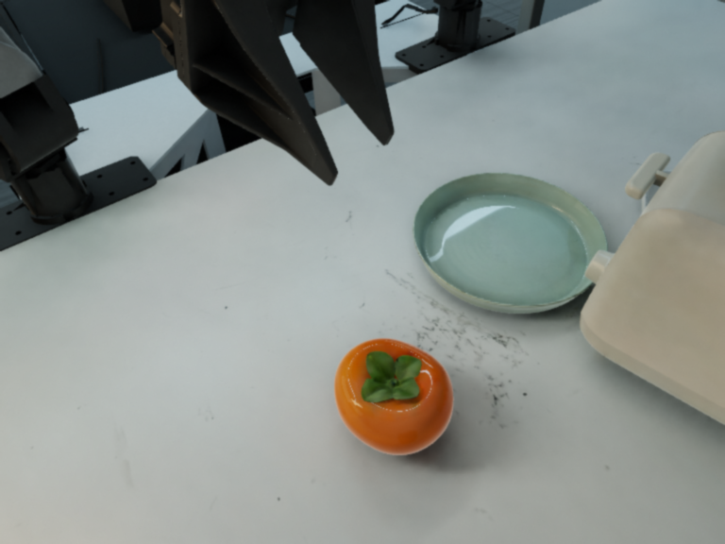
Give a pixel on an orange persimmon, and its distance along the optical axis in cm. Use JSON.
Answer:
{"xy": [392, 387], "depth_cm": 37.0}

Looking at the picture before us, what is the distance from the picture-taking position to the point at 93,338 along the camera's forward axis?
46.8 centimetres

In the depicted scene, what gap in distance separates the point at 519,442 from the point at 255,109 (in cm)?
29.9

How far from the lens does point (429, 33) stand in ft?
2.803

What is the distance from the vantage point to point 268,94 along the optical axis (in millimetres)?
235

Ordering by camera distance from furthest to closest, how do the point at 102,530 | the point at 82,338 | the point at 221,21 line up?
the point at 82,338, the point at 102,530, the point at 221,21

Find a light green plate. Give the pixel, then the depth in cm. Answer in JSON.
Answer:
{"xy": [520, 226], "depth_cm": 53.9}

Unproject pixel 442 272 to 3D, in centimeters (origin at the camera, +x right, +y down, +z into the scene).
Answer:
(7.5, 0.0, 50.3)

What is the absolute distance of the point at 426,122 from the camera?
2.220 ft

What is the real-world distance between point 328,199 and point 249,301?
0.510 feet

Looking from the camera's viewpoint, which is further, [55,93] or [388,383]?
[55,93]

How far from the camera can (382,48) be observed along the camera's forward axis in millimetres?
825

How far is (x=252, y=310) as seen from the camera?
0.484 meters

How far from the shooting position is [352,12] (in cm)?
23.1

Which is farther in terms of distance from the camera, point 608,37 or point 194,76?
point 608,37

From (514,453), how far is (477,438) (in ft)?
0.091

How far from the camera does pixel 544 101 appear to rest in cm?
70.1

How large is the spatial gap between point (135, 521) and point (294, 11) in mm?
913

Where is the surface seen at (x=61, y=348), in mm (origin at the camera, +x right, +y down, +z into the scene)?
(-261, 67, 461)
